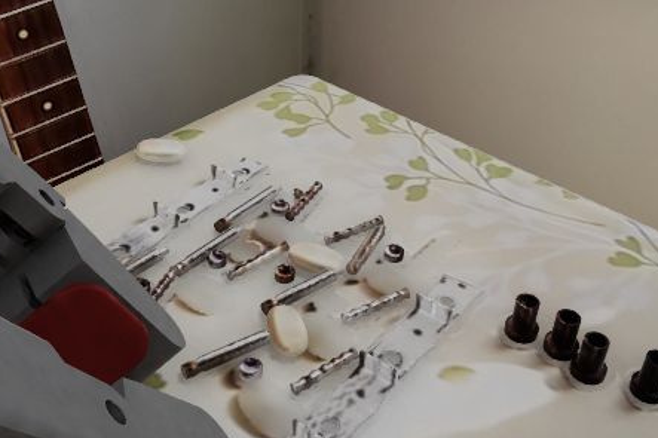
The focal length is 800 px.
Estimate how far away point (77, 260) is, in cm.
21.0
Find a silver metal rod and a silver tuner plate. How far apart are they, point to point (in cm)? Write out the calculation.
Silver metal rod: at (187, 367), depth ≈ 24.8 cm
Silver tuner plate: at (360, 406), depth ≈ 24.1 cm
Offset across the image ≈ 5.4 cm
Depth offset = 24.8 - 24.1 = 0.7 cm
Distance = √(offset across the image² + depth offset²) = √(5.4² + 0.7²) = 5.4 cm
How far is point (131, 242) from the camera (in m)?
0.303
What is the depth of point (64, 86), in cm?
47.1
